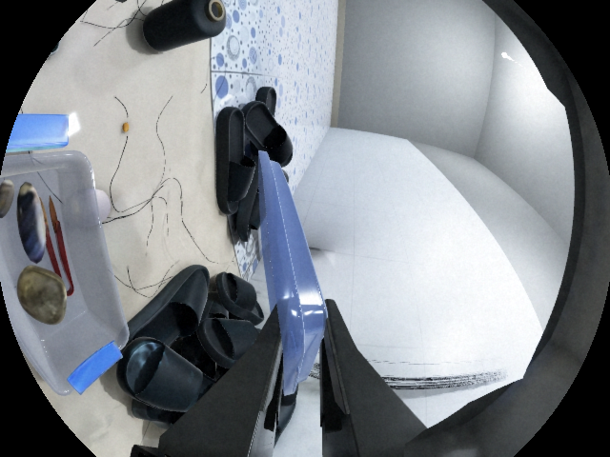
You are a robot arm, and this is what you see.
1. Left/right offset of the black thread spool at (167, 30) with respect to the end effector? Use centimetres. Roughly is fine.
17 cm left
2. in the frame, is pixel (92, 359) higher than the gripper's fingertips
no
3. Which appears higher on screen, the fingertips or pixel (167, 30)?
pixel (167, 30)
